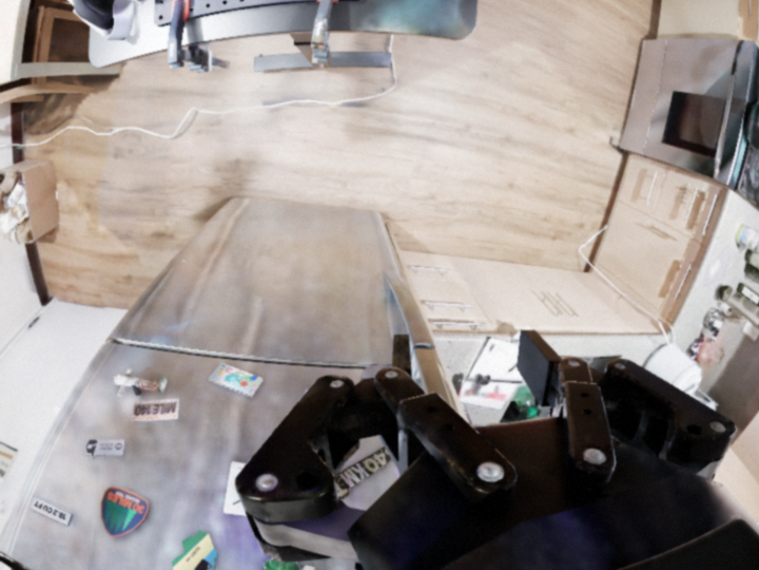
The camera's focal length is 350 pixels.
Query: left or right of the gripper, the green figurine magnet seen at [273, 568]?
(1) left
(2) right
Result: 1
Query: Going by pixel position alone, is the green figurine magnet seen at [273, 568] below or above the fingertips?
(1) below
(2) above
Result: 1
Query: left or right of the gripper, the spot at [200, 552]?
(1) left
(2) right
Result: 1
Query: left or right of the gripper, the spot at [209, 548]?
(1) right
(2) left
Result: 2
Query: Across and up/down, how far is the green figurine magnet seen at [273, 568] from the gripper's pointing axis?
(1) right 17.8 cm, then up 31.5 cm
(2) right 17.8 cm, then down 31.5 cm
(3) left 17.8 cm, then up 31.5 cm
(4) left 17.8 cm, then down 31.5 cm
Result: 4
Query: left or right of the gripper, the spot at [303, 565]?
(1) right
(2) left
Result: 2
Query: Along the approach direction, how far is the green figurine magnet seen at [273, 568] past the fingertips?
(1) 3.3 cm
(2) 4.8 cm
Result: 2
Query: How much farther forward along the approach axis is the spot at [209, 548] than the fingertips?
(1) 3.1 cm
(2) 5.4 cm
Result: 2
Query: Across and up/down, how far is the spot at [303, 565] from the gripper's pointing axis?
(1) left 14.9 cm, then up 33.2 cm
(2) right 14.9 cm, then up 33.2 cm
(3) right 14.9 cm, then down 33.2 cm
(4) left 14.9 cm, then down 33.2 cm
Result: 4
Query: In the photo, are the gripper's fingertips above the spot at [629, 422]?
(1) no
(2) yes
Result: 2
